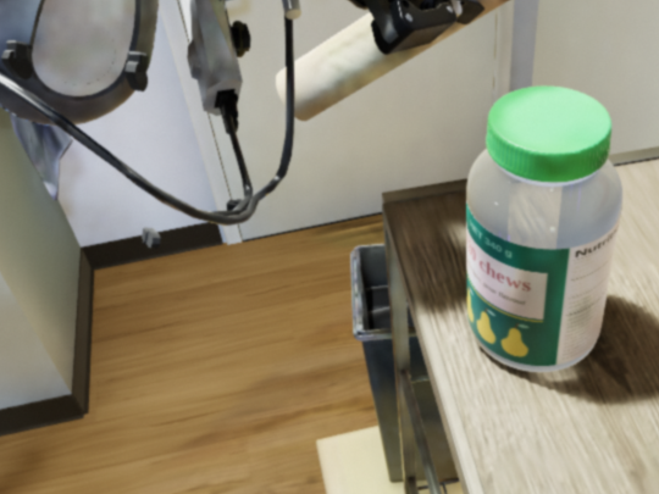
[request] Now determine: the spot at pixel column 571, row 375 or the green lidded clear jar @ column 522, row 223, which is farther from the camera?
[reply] the spot at pixel column 571, row 375
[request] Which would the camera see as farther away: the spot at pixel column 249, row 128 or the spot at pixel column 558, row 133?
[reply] the spot at pixel column 249, row 128
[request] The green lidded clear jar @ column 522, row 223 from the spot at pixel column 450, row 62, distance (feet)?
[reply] 6.7 feet
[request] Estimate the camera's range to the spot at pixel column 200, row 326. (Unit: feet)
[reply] 7.9 feet
